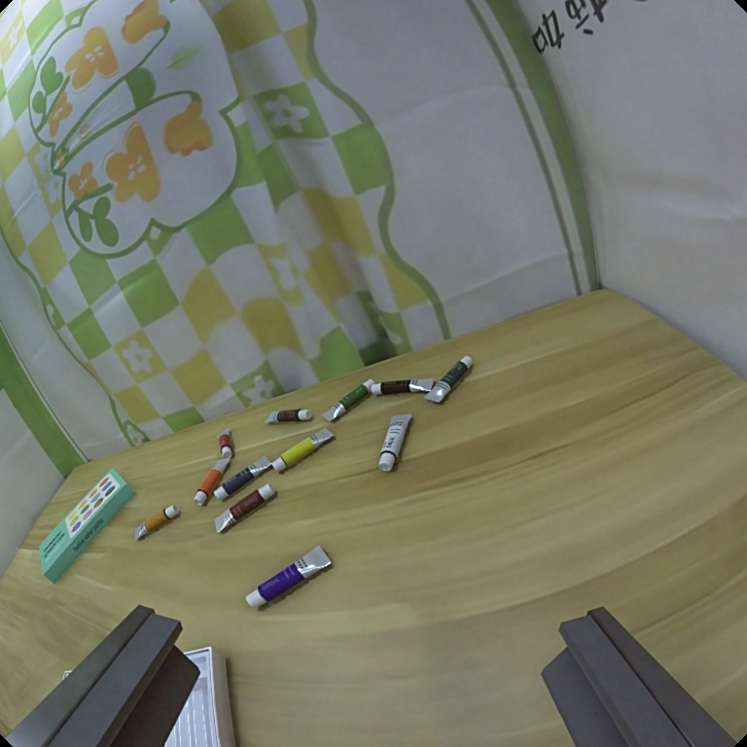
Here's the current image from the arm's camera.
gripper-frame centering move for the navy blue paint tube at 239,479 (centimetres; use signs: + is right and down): [-12.7, 5.7]
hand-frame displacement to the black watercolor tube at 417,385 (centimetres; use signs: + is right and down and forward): [4.4, -2.9, 27.5]
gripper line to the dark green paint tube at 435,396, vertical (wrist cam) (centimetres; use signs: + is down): -2.2
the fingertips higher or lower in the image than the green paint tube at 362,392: lower
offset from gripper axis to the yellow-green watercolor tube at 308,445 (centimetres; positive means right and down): [-6.0, 2.5]
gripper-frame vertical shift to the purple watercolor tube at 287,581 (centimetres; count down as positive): 8.4
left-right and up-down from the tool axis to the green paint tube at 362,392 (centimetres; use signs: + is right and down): [-1.1, -1.9]
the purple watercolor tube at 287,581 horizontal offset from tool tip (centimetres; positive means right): -5.6
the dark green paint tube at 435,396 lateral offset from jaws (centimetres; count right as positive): 5.7
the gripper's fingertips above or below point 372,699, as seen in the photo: above
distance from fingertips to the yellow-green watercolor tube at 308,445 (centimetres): 26.0
